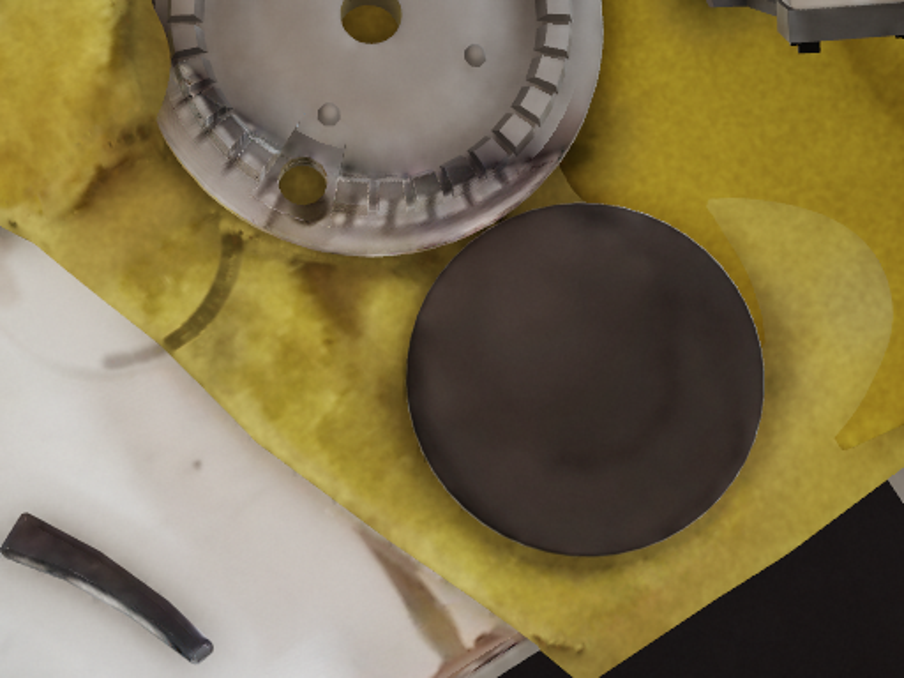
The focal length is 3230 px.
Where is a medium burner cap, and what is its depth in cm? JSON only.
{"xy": [602, 419], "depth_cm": 67.8}
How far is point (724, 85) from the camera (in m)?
0.70
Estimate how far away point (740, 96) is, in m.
0.70
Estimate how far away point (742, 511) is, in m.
0.68
